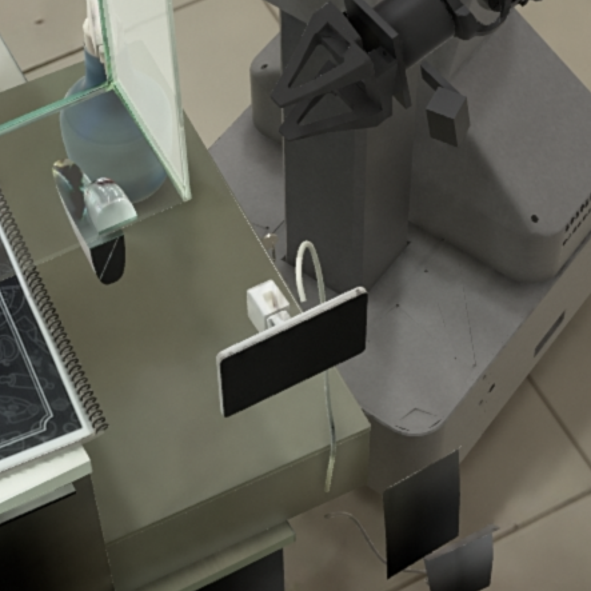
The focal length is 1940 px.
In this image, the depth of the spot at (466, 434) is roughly 2.53 m.
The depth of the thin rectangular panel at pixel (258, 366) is 1.40 m.
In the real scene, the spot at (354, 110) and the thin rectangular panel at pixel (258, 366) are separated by 0.26 m, point to point.
